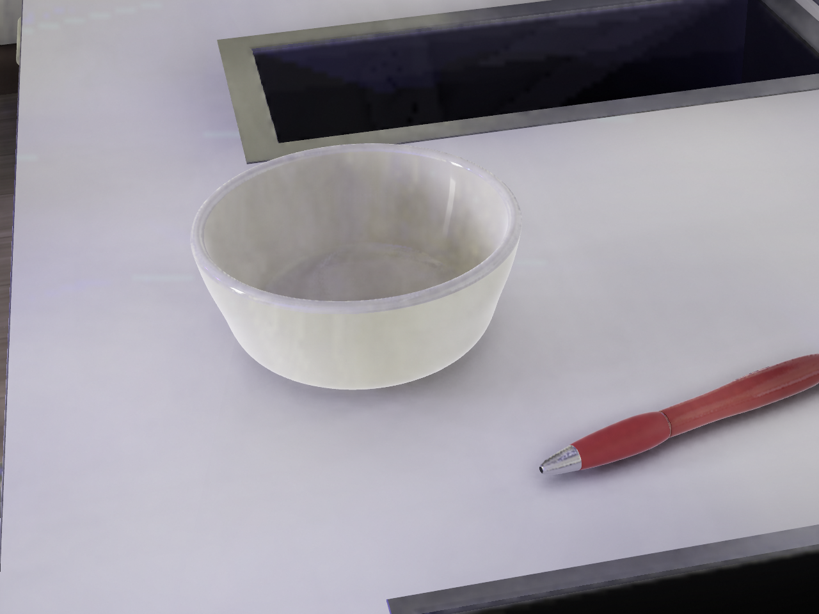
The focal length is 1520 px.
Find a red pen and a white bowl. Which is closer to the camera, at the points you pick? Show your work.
Red pen: at (651, 430), depth: about 55.5 cm
White bowl: at (292, 282), depth: about 64.5 cm
Depths: 55.5 < 64.5
Answer: red pen
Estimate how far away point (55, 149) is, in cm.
79.5
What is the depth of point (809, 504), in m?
0.534
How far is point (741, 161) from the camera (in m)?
0.751
